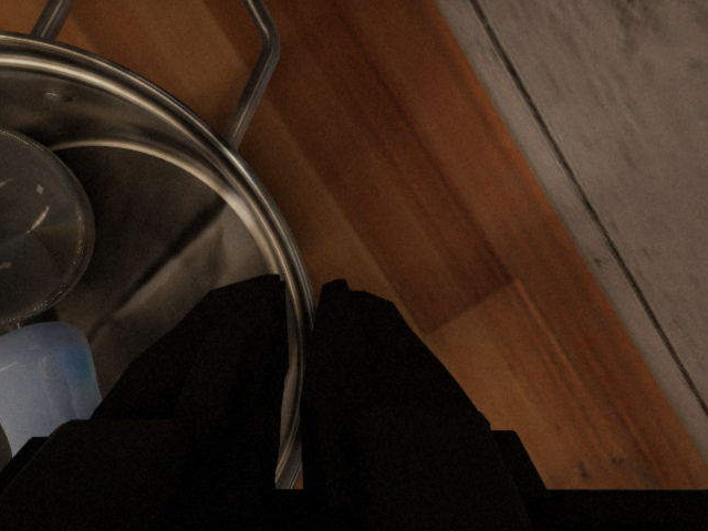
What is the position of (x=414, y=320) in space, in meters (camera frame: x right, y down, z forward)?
(0.017, 0.015, 0.111)

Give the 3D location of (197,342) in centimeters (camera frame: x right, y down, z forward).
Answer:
(-2.1, 1.0, 5.1)

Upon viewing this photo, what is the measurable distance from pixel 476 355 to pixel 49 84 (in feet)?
0.37

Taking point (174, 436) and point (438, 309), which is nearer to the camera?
point (174, 436)

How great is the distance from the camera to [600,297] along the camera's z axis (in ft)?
0.37

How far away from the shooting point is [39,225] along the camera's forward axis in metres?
0.08

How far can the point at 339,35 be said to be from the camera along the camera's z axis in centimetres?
9.9

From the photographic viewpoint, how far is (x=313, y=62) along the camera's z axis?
99 mm

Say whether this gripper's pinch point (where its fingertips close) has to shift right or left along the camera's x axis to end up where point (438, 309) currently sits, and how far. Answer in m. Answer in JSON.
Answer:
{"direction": "right", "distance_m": 0.033}

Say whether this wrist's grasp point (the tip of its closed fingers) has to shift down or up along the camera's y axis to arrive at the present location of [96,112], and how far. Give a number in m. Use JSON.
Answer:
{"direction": "up", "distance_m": 0.042}

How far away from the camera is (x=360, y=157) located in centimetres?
10.3

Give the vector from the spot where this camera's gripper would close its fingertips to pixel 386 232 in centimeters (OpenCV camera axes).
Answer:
(1.8, -2.1, 3.1)

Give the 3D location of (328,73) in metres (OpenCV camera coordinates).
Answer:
(-0.007, -0.049, 0.100)

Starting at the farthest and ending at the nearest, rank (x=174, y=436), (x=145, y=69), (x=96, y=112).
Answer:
(x=145, y=69), (x=96, y=112), (x=174, y=436)

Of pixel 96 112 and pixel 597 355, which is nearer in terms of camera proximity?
pixel 96 112

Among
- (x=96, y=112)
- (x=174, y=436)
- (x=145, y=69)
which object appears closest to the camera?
(x=174, y=436)

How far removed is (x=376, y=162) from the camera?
104 mm

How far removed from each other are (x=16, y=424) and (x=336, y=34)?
106mm

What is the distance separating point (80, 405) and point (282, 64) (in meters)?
0.09

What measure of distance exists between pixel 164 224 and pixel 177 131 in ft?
0.11

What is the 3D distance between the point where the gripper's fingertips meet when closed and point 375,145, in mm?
54

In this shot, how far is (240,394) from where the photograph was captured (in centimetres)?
4.4

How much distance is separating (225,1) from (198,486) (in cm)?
10.7

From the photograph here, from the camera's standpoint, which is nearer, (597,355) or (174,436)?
(174,436)

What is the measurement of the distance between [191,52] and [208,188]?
1.57 inches

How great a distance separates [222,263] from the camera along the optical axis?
88 mm

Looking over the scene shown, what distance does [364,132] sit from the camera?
0.10 metres
